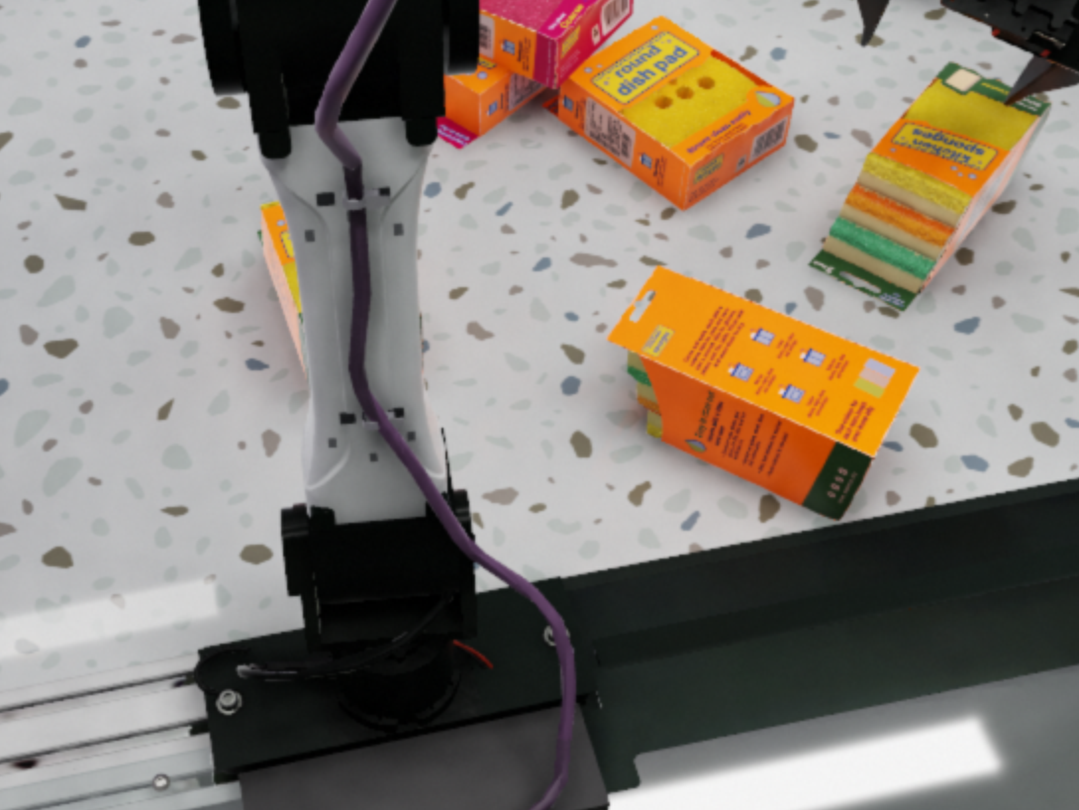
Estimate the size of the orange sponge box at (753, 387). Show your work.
Real size ≈ 16.0 cm
Endpoints: (615, 323), (880, 446)
Apparent size = √((880 − 615)² + (446 − 323)²) = 292 px
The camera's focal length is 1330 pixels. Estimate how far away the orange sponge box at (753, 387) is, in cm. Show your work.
Distance = focal length × real size / apparent size = 1330 × 16.0 / 292 = 72.9 cm
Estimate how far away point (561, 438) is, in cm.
81.5
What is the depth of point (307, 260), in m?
0.497
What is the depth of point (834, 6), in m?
1.039
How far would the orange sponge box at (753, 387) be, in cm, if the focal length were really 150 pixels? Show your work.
Distance = focal length × real size / apparent size = 150 × 16.0 / 292 = 8.2 cm
